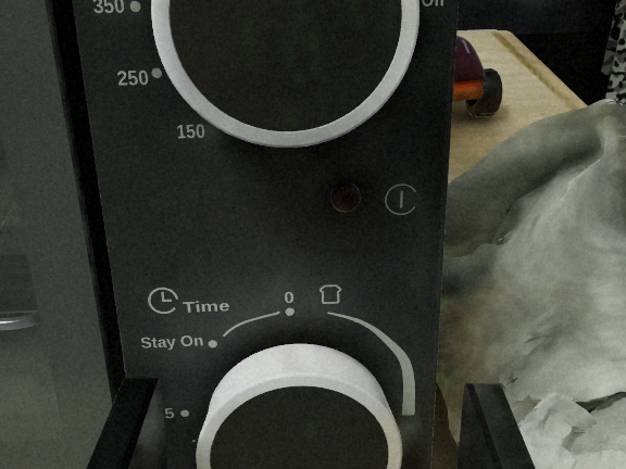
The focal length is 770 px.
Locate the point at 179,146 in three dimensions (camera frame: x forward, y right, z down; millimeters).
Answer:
(148, -26, -17)

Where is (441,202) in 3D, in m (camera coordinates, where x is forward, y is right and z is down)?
(0.156, 0.026, -0.006)

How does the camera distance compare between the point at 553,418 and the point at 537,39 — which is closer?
the point at 553,418

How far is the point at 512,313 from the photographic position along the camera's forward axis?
0.204 m

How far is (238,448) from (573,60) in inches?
57.28

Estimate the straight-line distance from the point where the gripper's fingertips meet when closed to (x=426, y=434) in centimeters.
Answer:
3.5

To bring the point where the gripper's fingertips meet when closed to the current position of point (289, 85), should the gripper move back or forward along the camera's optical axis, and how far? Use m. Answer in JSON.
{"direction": "back", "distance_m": 0.034}

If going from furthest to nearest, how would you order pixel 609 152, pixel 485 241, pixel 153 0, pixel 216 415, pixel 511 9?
1. pixel 511 9
2. pixel 485 241
3. pixel 609 152
4. pixel 216 415
5. pixel 153 0

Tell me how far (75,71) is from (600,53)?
1476 mm

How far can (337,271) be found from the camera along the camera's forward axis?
161 mm

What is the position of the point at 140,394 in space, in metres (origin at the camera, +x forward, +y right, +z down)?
(0.144, -0.032, 0.030)

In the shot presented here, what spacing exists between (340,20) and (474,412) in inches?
2.93

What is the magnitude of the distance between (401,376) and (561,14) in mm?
1389

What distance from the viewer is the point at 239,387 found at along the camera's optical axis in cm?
15.2

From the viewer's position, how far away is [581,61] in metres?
1.469

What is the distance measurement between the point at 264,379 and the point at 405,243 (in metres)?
0.040

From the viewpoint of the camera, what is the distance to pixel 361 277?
16.2 centimetres

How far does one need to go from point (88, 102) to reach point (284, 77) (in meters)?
0.041

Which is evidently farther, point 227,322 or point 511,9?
point 511,9

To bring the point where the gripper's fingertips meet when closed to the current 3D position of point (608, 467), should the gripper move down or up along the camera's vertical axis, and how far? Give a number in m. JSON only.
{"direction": "down", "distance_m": 0.020}

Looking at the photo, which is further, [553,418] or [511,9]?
[511,9]

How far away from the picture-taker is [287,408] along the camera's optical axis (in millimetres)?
153

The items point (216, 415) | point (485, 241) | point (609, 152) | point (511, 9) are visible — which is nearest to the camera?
point (216, 415)

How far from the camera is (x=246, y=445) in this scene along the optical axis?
0.512 feet

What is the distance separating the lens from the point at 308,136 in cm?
13.0

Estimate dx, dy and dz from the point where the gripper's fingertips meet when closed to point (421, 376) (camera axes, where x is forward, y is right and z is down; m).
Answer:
(0.013, 0.024, -0.004)

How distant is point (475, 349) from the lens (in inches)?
8.53
